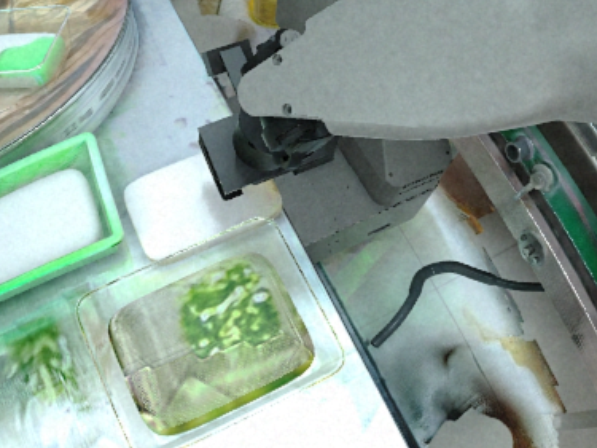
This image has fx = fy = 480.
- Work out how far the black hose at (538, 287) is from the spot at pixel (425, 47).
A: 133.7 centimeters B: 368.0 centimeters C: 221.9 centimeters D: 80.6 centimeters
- A
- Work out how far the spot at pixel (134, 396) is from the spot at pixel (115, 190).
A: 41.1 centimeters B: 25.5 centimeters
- B
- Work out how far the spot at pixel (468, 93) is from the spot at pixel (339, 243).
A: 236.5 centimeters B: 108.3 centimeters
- B
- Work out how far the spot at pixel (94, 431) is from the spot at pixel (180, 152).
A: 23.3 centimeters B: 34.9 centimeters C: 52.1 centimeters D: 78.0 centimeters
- B
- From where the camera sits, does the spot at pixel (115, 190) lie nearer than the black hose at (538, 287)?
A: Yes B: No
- A
